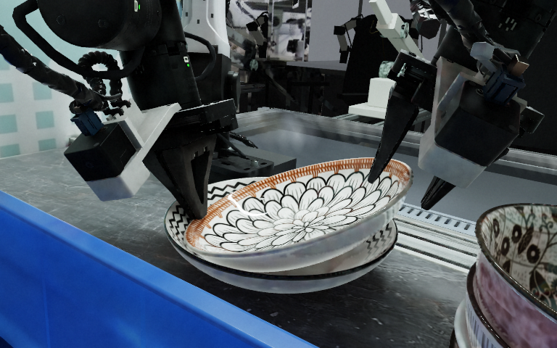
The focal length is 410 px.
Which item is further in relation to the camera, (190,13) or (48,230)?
(190,13)

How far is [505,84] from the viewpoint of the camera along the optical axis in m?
0.193

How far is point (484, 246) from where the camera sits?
0.465ft

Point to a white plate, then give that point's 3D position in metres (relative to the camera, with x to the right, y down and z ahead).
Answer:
(337, 224), at (0.052, 0.044, 0.355)

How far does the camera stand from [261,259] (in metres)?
0.272

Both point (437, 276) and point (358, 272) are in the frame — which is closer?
point (358, 272)

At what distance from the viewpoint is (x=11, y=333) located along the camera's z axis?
0.774 ft

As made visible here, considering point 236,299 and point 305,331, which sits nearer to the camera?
point 305,331

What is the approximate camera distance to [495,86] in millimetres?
196

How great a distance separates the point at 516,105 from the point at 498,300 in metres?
0.118

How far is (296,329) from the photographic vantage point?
0.933 feet

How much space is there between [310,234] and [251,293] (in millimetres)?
72

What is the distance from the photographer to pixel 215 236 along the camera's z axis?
14.89 inches

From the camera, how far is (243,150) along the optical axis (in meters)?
0.659

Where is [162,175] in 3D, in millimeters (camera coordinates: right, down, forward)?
(-101, 1, 354)

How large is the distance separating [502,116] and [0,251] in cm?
27.4

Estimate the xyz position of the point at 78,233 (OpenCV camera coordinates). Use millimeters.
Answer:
(-92, 28, 188)

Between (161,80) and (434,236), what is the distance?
0.318m
